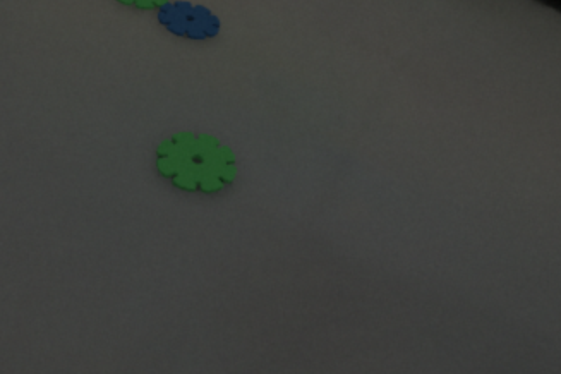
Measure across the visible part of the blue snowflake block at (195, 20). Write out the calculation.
Physical size ≈ 3.2 cm
Edge pixels: (159, 20), (219, 20)
Apparent size = 219 - 159 = 60 px
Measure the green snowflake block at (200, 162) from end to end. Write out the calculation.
Physical size ≈ 3.2 cm
Edge pixels: (157, 158), (236, 167)
Apparent size = sqrt((236 - 157)^2 + (167 - 158)^2) = 80 px
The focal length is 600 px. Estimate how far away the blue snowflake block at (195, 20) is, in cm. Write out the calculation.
Depth = focal length * physical size / apparent size = 600 * 3.2 / 60 = 32.0 cm
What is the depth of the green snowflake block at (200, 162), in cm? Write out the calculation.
Depth = focal length * physical size / apparent size = 600 * 3.2 / 80 = 24.0 cm
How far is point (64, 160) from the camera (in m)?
0.23
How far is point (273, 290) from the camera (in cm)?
21.4
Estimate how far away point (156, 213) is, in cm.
22.3
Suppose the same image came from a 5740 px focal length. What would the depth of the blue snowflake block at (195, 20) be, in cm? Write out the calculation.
Depth = focal length * physical size / apparent size = 5740 * 3.2 / 60 = 306.1 cm
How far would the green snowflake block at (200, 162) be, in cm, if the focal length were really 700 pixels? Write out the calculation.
Depth = focal length * physical size / apparent size = 700 * 3.2 / 80 = 28.0 cm
